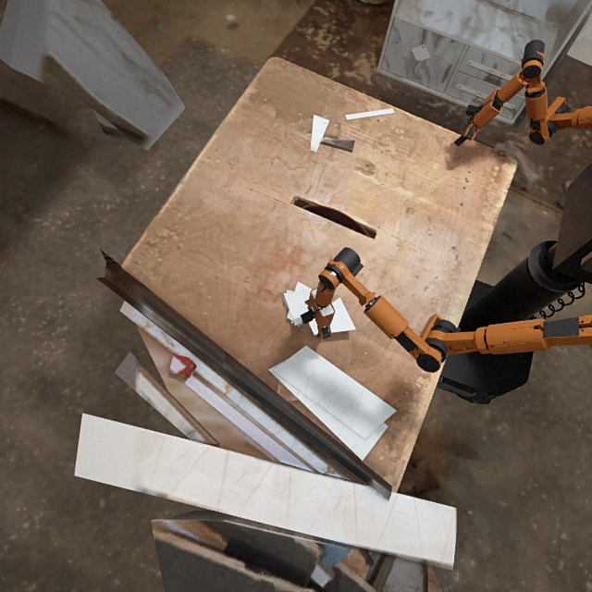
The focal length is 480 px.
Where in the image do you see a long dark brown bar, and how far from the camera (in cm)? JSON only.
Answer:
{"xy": [156, 304], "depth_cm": 142.6}

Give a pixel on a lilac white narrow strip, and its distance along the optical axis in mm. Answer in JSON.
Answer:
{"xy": [215, 399], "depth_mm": 1355}

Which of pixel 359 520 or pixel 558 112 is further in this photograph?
pixel 558 112

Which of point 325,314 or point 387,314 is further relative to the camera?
point 325,314

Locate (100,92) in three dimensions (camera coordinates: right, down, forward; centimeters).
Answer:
(-91.6, -95.5, 224.2)

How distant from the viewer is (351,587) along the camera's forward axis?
1205mm

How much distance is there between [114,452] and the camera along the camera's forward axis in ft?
4.145

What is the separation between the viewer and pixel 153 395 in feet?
4.394

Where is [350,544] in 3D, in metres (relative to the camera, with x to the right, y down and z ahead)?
(0.139, 0.636, 1.226)

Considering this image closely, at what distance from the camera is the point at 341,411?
4.449ft

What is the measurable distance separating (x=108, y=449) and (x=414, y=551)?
0.841 m

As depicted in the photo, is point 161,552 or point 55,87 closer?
point 161,552

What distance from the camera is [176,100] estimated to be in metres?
2.249

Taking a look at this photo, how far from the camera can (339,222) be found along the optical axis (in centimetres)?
162.0

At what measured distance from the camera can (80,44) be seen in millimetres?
2345

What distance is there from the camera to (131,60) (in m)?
2.332

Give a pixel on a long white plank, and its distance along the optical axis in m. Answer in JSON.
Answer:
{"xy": [222, 481], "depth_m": 1.260}

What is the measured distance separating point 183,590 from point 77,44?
7.905 ft

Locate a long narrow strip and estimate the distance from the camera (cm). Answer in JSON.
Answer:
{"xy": [139, 372], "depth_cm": 136.2}

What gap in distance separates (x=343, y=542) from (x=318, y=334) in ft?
1.784

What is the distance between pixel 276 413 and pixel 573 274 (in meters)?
0.853
